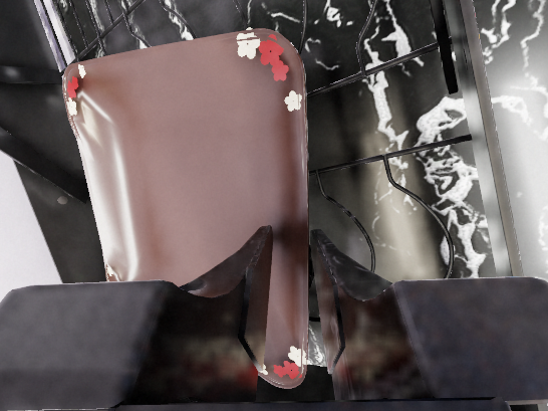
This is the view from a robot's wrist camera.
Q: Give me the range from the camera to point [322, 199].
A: roughly 16.7 cm
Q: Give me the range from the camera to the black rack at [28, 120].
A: roughly 22.4 cm
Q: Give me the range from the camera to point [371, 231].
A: roughly 15.8 cm
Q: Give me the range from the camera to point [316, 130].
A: roughly 15.5 cm
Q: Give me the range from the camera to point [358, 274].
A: roughly 8.5 cm
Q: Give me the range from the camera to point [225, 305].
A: roughly 6.5 cm
